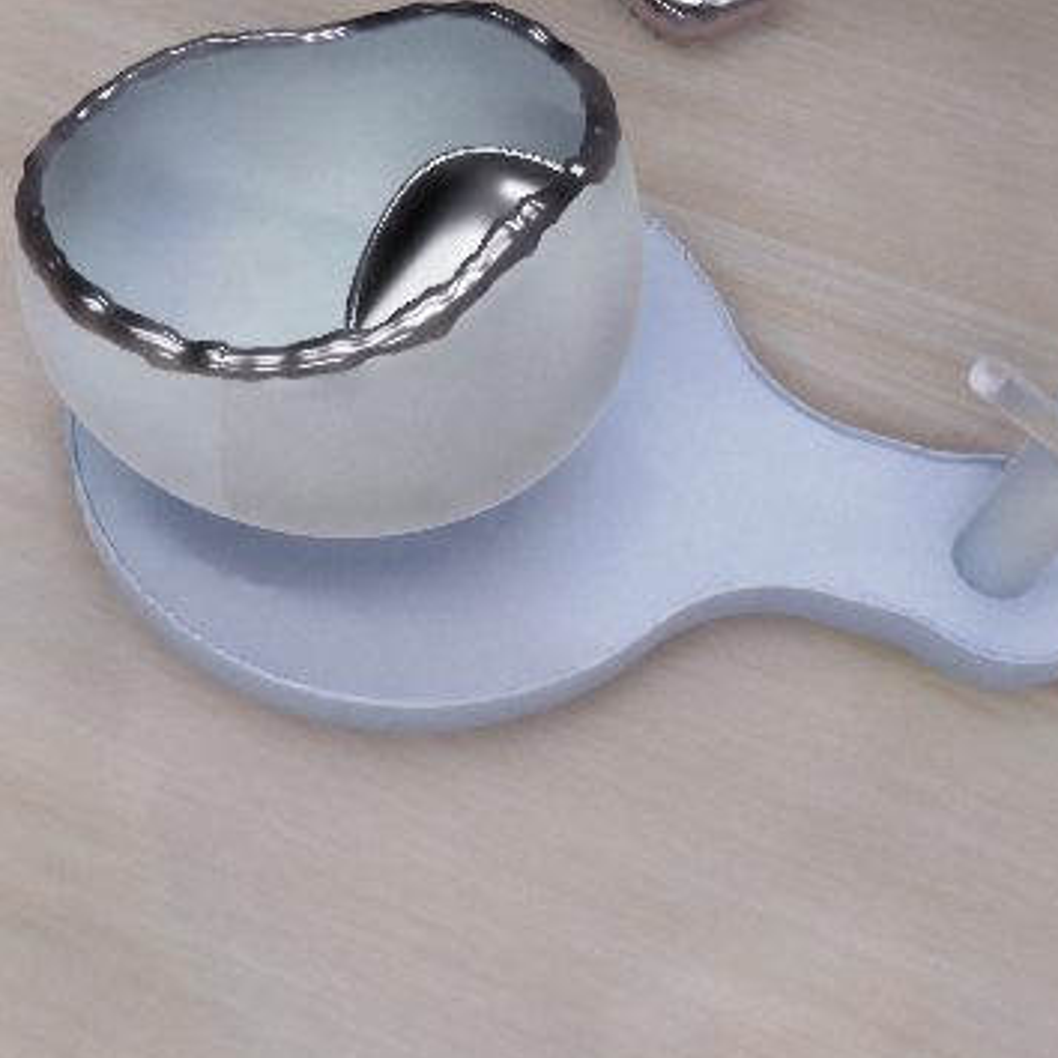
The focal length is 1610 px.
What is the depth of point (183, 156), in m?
0.39
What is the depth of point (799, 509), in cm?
38.5
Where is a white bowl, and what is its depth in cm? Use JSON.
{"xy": [276, 324], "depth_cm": 39.9}
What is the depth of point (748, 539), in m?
0.38
